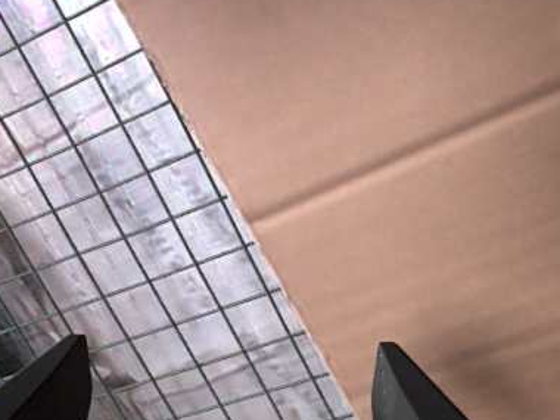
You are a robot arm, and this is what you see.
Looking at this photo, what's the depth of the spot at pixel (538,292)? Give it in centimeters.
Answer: Close to 17.5cm.
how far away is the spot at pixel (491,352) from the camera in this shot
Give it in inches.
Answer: Depth: 7.2in.
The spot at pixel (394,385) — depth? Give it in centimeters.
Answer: Somewhere near 10.1cm.
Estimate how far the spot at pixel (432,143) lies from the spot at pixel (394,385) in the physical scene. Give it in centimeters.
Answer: Roughly 7.9cm.
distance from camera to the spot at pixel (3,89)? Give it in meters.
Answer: Depth: 0.236m.
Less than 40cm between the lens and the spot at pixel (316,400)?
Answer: Yes
